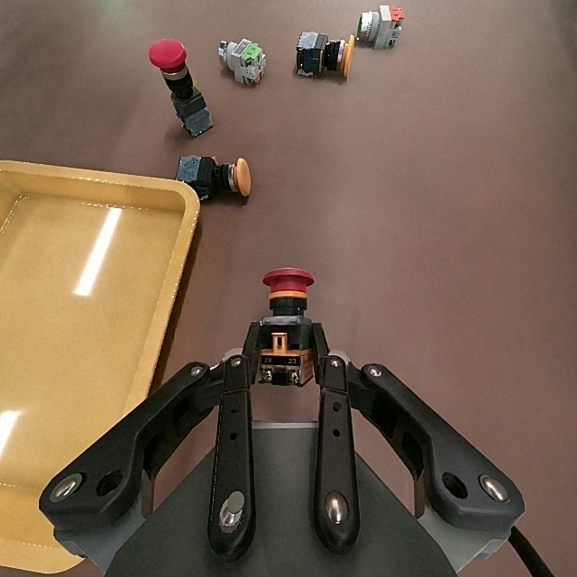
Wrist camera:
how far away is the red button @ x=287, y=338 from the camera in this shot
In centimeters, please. It's about 12.4 centimeters away.
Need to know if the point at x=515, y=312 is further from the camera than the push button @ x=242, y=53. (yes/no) no
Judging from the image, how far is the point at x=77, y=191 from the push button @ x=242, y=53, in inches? Somewhere around 11.2 inches.
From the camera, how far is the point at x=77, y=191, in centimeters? About 23.3 centimeters.
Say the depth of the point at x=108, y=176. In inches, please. I'd say 8.6 inches.
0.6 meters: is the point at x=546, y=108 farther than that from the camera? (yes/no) no
